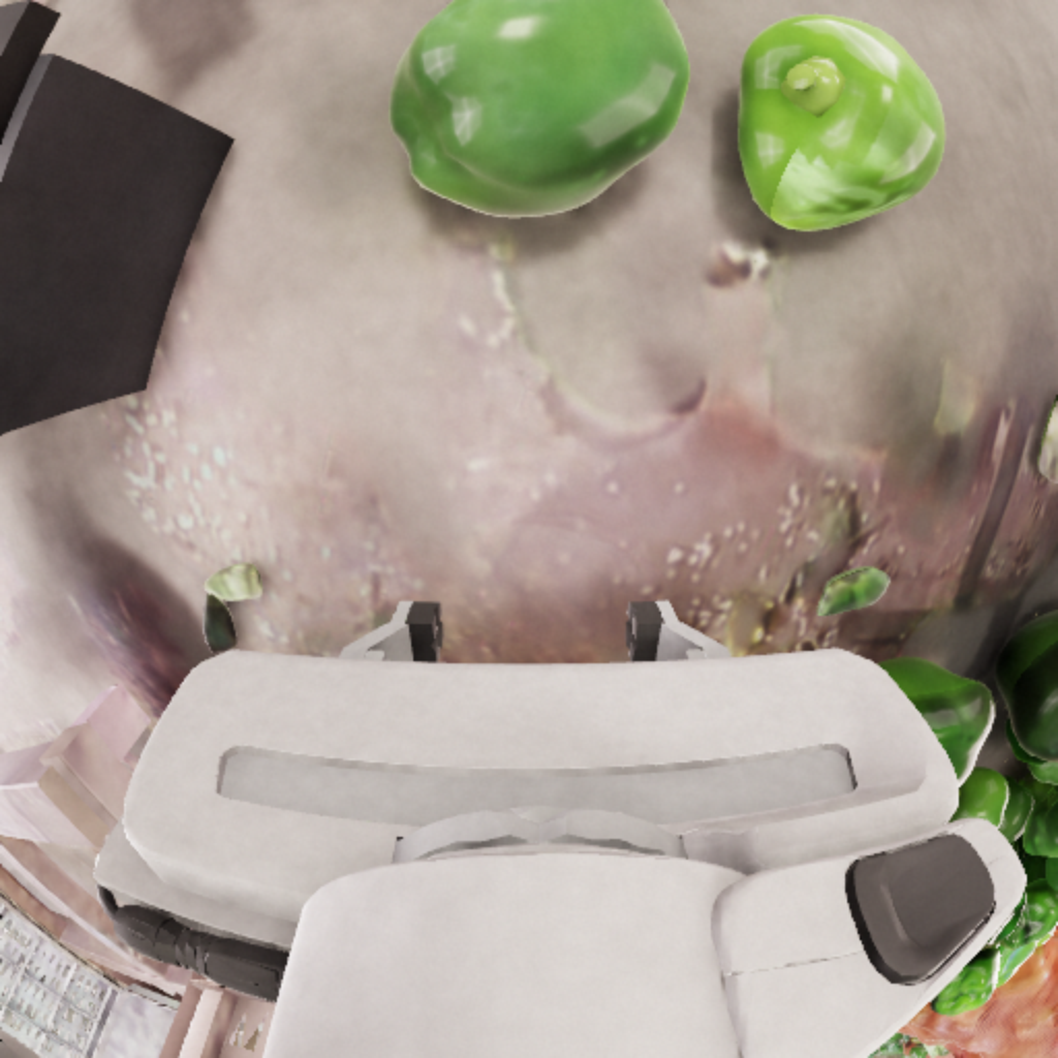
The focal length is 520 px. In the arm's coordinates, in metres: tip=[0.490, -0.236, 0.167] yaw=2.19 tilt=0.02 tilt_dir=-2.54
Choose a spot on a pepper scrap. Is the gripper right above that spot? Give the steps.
Pepper scrap: pixel (850, 589)
Spot straight below the gripper: (533, 537)
Gap right in the image ~ 0.179 m
Gap up in the image ~ -0.028 m
Image right, in the arm's axes = (cos(yaw), sin(yaw)) = (cos(2.19), sin(2.19)) = (-0.580, 0.814)
Image up, in the arm's axes = (-sin(yaw), cos(yaw)) = (-0.814, -0.580)
Move = gap right * image right + gap up * image up = 0.179 * (-0.580, 0.814) + (-0.028) * (-0.814, -0.580) = (-0.081, 0.162) m
New position = tip + move = (0.490, -0.236) + (-0.081, 0.162) = (0.409, -0.074) m
Distance to move = sqrt((-0.081)**2 + 0.162**2) = 0.181 m
Lined up (within 0.02 m)? 0.181 >= 0.02, so no
